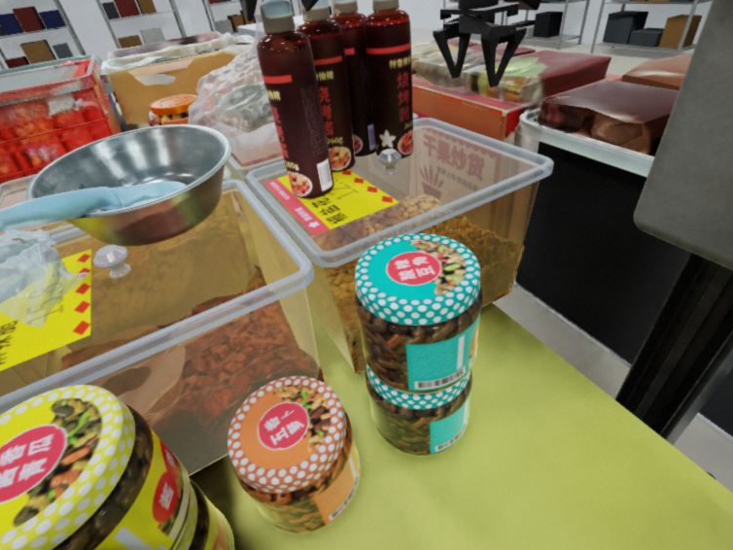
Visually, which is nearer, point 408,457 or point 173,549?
point 173,549

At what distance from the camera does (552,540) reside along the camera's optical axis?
32.0cm

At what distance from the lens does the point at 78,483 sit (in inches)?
7.58

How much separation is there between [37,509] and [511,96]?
1.688 metres

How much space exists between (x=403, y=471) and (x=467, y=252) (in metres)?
0.226

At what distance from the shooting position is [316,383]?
0.346 m

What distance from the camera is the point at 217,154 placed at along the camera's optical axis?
442 millimetres

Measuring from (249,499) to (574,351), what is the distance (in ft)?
4.418

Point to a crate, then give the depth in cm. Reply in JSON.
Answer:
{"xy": [191, 50], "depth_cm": 133.2}

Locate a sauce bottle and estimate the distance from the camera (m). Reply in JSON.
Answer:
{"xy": [388, 94], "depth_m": 0.440}

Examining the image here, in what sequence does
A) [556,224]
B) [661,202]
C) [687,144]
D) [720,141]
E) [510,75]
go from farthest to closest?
1. [510,75]
2. [556,224]
3. [661,202]
4. [687,144]
5. [720,141]

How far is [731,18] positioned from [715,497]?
0.412m

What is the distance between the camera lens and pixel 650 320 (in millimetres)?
1196

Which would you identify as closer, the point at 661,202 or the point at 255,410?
the point at 255,410

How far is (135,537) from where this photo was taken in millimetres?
219

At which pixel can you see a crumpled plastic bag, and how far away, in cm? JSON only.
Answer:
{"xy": [22, 280], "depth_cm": 29.6}

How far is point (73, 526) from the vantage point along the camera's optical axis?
0.616ft

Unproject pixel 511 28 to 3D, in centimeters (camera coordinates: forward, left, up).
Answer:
(53.2, -20.0, 33.9)

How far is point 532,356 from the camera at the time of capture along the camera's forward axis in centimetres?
46.6

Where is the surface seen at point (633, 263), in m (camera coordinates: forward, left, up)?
(1.178, -0.813, 0.034)
